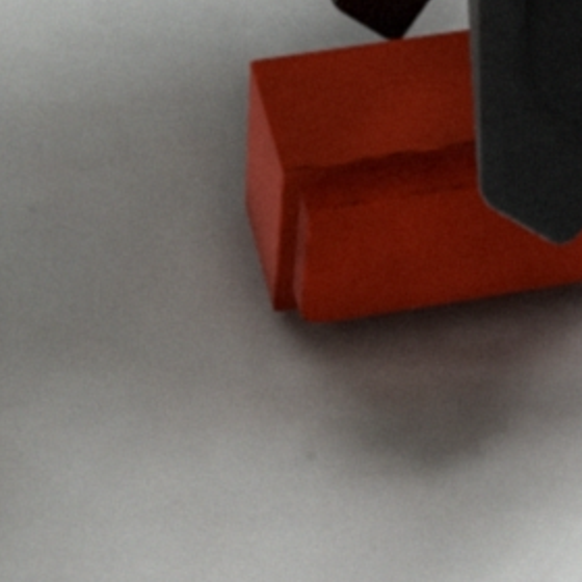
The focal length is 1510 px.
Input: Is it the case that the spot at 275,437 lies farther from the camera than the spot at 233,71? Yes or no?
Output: no
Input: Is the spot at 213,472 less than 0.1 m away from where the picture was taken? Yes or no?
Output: no
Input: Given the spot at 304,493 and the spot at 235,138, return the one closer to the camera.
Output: the spot at 304,493
